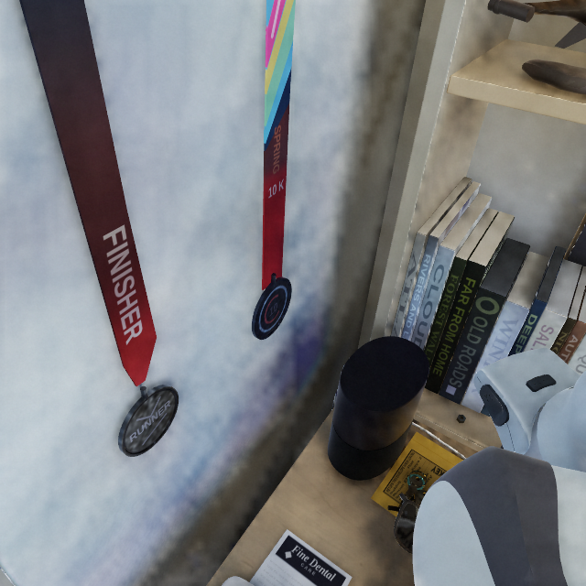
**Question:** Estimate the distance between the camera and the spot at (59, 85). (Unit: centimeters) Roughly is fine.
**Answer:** 27

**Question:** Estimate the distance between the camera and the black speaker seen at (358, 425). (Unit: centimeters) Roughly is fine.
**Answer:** 59

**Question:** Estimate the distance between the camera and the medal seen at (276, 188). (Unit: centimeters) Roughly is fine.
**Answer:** 52

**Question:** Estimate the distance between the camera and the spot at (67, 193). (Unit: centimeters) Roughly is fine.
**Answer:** 31

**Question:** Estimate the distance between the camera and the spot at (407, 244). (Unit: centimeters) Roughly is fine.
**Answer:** 61

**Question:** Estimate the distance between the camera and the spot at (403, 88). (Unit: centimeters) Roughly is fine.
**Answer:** 74

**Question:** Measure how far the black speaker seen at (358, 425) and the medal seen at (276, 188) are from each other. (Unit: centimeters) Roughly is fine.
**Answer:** 30

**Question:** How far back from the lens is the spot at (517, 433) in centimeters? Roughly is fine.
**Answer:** 33

